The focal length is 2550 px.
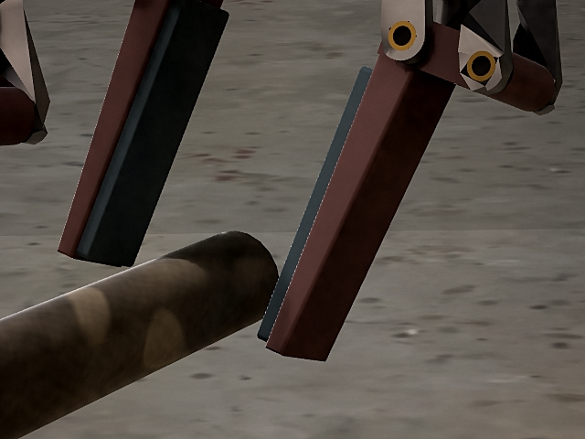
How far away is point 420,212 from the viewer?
1.957 m

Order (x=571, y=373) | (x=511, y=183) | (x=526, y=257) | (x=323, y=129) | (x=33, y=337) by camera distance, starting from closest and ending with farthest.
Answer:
1. (x=33, y=337)
2. (x=571, y=373)
3. (x=526, y=257)
4. (x=511, y=183)
5. (x=323, y=129)

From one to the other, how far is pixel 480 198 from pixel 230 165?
23.9cm

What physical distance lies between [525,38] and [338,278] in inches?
2.45

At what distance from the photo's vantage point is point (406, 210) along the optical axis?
1963 mm

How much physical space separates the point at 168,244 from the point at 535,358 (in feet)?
1.263

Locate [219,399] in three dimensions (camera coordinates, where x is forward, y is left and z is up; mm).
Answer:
(1522, 43, -107)

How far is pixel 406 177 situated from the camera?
0.525m

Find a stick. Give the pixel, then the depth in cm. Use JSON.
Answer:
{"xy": [176, 303], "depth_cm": 52.1}

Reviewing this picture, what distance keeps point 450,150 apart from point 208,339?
164.2 centimetres

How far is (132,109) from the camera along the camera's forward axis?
1.759 feet

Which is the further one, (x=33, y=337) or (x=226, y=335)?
(x=226, y=335)

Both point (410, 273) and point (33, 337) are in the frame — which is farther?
point (410, 273)

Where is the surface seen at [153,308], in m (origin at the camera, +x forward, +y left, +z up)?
(0.515, 0.028, -0.018)

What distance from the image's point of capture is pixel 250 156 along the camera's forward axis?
7.079ft

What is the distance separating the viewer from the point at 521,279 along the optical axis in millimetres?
1766

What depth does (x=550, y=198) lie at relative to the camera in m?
1.994

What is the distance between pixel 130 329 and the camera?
507 mm
